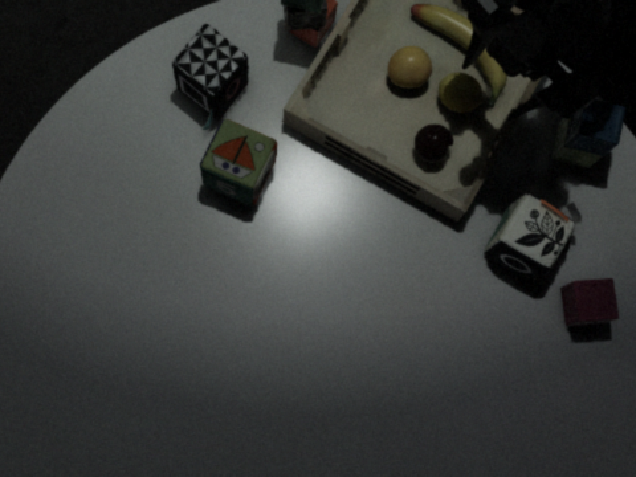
The vector from the crimson cube seen at (587, 302) to the blue block seen at (600, 129) has a length of twenty-two centimetres.
Out of point (127, 17) and the yellow fruit seen at (452, 86), the one further from the camera is point (127, 17).
The distance between the camera and point (206, 342) comes out to one hundred fourteen centimetres.
From the lens, point (543, 304) is about one hundred eighteen centimetres away.
The distance between the camera and the yellow banana seen at (461, 33) comes out to one hundred twenty-two centimetres.
